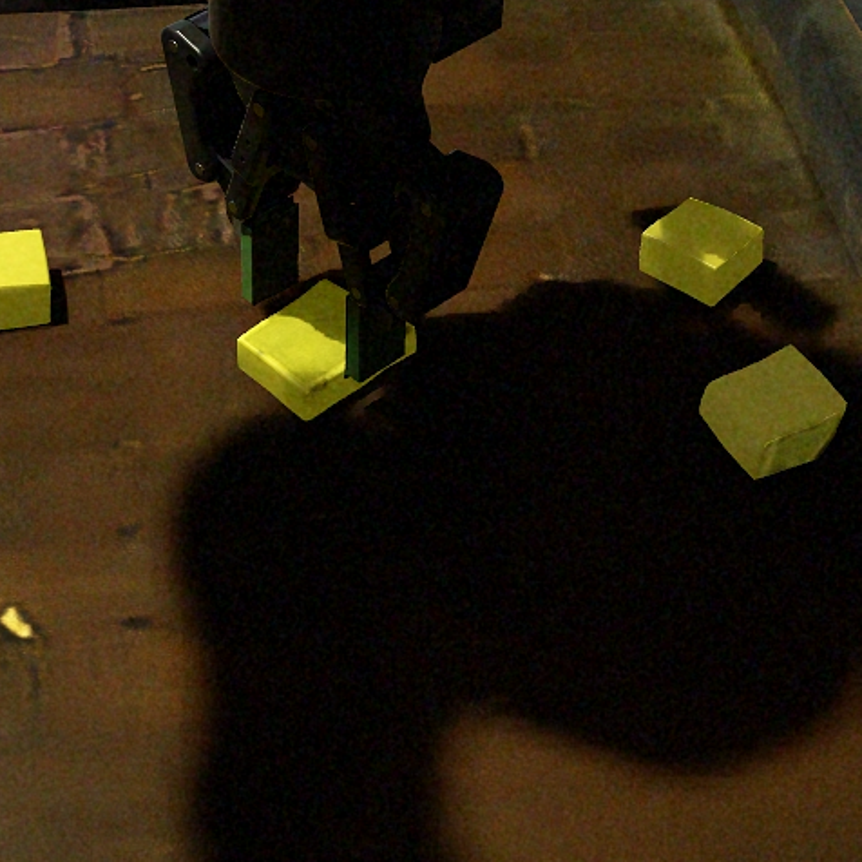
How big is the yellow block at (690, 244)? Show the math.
Physical size ≈ 4.2 cm
Edges: (652, 225), (748, 273)
Size in the image = √((748 − 652)² + (273 − 225)²) = 107 px
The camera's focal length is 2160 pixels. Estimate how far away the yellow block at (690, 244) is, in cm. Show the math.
Depth = focal length × physical size ÷ size in the image = 2160 × 4.2 ÷ 107 = 84.8 cm
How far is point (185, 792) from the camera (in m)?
0.658
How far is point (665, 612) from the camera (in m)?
0.709
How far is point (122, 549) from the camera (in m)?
0.730
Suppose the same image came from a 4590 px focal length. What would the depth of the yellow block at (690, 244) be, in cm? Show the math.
Depth = focal length × physical size ÷ size in the image = 4590 × 4.2 ÷ 107 = 180.2 cm
